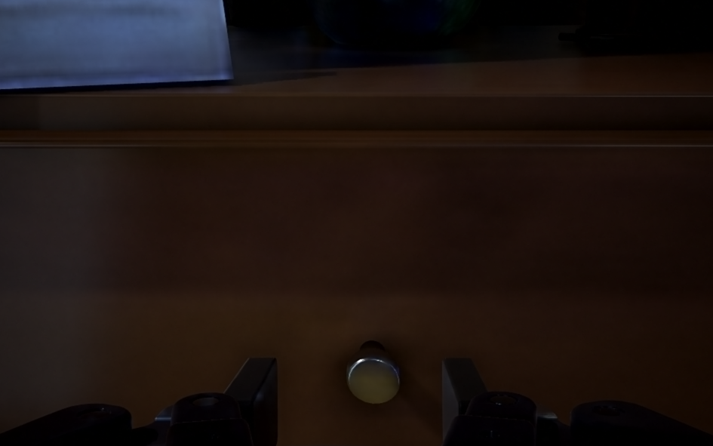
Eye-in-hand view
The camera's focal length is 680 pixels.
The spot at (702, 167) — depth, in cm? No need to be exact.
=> 17 centimeters
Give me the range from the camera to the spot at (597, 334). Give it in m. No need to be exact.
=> 0.19 meters
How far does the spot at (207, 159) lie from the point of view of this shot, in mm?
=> 173 millimeters
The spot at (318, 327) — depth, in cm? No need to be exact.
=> 19 centimeters
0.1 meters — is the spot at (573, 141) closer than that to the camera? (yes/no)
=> no
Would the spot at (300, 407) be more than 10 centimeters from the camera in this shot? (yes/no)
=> yes
